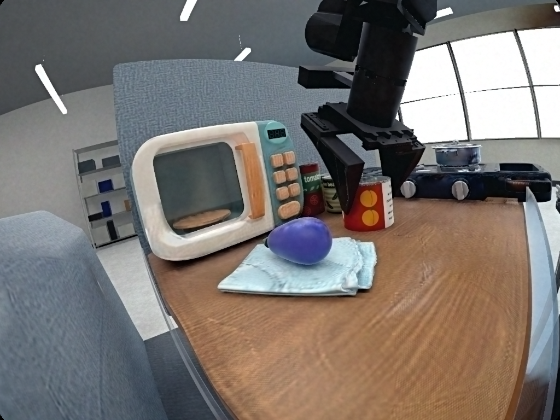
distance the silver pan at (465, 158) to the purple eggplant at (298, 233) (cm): 33.5
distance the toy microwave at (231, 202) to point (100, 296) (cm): 22.7
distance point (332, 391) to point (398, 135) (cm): 23.8
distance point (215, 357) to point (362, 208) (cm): 21.3
